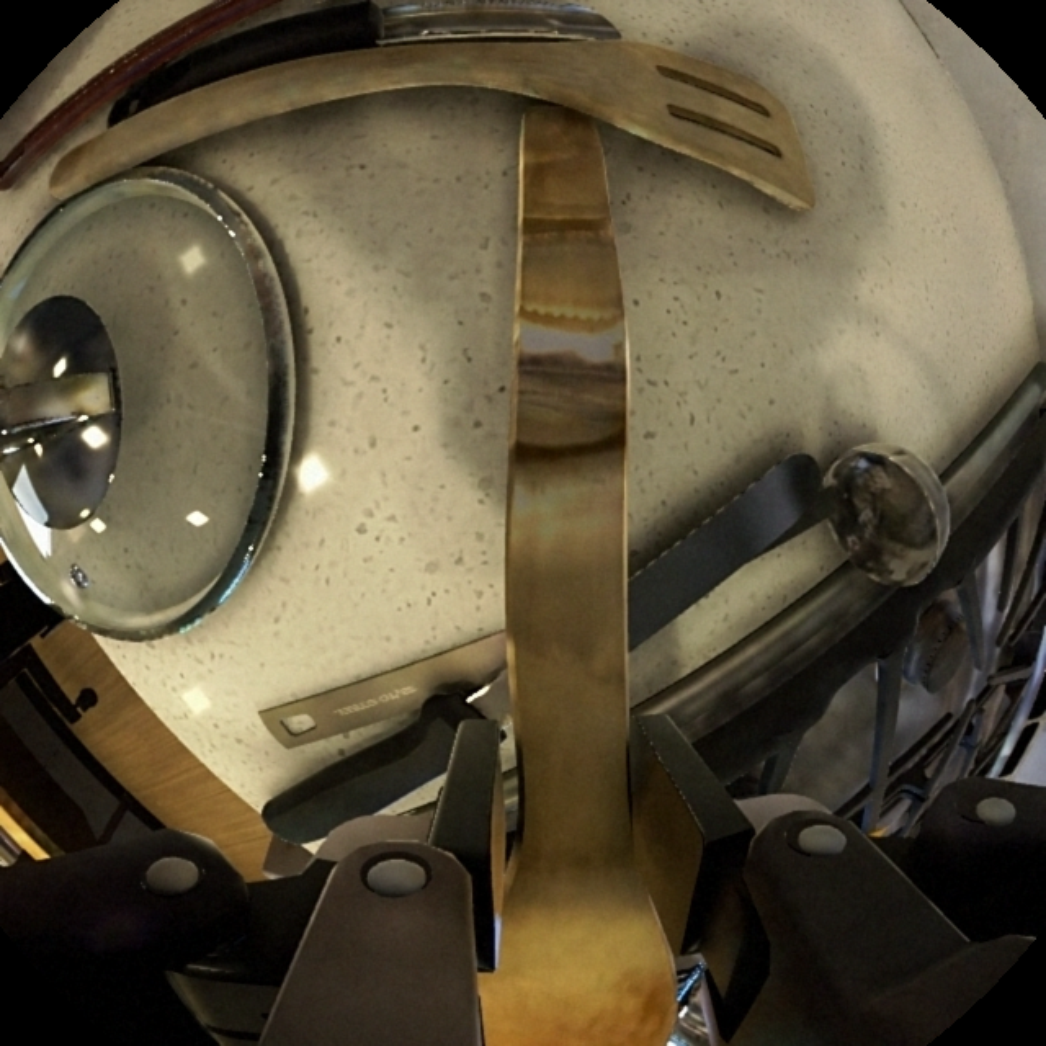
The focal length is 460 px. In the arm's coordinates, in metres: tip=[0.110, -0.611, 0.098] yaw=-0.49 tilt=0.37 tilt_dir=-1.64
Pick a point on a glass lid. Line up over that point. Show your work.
Glass lid: at (107, 381)
Going straight down, the gripper lands at: (507, 578)
Offset right in the image: about -0.117 m
Offset up in the image: about 0.075 m
Image right, in the arm's axes = (cos(yaw), sin(yaw)) = (cos(-0.49), sin(-0.49)) = (0.882, -0.471)
Image up, in the arm's axes = (-sin(yaw), cos(yaw)) = (0.471, 0.882)
Move = offset right * image right + offset up * image up = -0.117 * (0.882, -0.471) + 0.075 * (0.471, 0.882) = (-0.068, 0.121) m
New position = tip + move = (0.110, -0.611) + (-0.068, 0.121) = (0.042, -0.490) m
Distance to move = sqrt((-0.068)^2 + 0.121^2) = 0.139 m
Lined up already (within 0.02 m)? 0.139 >= 0.02, so no
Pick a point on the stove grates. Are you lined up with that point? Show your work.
Stove grates: at (768, 741)
Going straight down, the gripper lands at: (507, 578)
Offset right in the image: about 0.093 m
Offset up in the image: about -0.058 m
Image right, in the arm's axes = (cos(yaw), sin(yaw)) = (cos(-0.49), sin(-0.49)) = (0.882, -0.471)
Image up, in the arm's axes = (-sin(yaw), cos(yaw)) = (0.471, 0.882)
Move = offset right * image right + offset up * image up = 0.093 * (0.882, -0.471) + (-0.058) * (0.471, 0.882) = (0.055, -0.095) m
New position = tip + move = (0.110, -0.611) + (0.055, -0.095) = (0.165, -0.706) m
Distance to move = sqrt(0.055^2 + (-0.095)^2) = 0.110 m
Lined up (within 0.02 m)? 0.110 >= 0.02, so no
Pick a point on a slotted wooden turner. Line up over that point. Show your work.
Slotted wooden turner: at (600, 89)
Going straight down, the gripper lands at: (507, 578)
Offset right in the image: about 0.025 m
Offset up in the image: about 0.161 m
Image right, in the arm's axes = (cos(yaw), sin(yaw)) = (cos(-0.49), sin(-0.49)) = (0.882, -0.471)
Image up, in the arm's axes = (-sin(yaw), cos(yaw)) = (0.471, 0.882)
Move = offset right * image right + offset up * image up = 0.025 * (0.882, -0.471) + 0.161 * (0.471, 0.882) = (0.098, 0.130) m
New position = tip + move = (0.110, -0.611) + (0.098, 0.130) = (0.208, -0.481) m
Distance to move = sqrt(0.098^2 + 0.130^2) = 0.163 m
Lined up already (within 0.02 m)? 0.163 >= 0.02, so no
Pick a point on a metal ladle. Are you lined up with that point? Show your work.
Metal ladle: at (878, 489)
Going straight down, the gripper lands at: (507, 578)
Offset right in the image: about 0.157 m
Offset up in the image: about 0.031 m
Image right, in the arm's axes = (cos(yaw), sin(yaw)) = (cos(-0.49), sin(-0.49)) = (0.882, -0.471)
Image up, in the arm's axes = (-sin(yaw), cos(yaw)) = (0.471, 0.882)
Move = offset right * image right + offset up * image up = 0.157 * (0.882, -0.471) + 0.031 * (0.471, 0.882) = (0.153, -0.047) m
New position = tip + move = (0.110, -0.611) + (0.153, -0.047) = (0.263, -0.658) m
Distance to move = sqrt(0.153^2 + (-0.047)^2) = 0.160 m
Lined up (within 0.02 m)? 0.160 >= 0.02, so no
